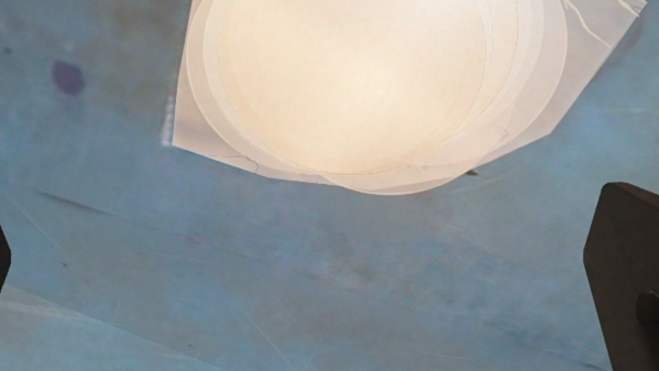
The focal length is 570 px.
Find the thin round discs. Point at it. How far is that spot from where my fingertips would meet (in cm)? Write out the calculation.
Where the fingertips would meet: pixel (295, 219), depth ~ 8.1 cm
Thin round discs: pixel (379, 20), depth ~ 13.9 cm
Forward = object depth - fingertip depth = 13.9 - 8.1 = 5.8 cm
Right of the fingertips ~ 1.5 cm
Down from the fingertips ~ -4.0 cm
Total distance = sqrt(forward**2 + right**2 + down**2) = sqrt(5.8**2 + 1.5**2 + (-4.0)**2) = 7.2 cm
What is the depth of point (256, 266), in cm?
20.3
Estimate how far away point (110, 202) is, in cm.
18.8
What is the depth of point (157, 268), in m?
0.203
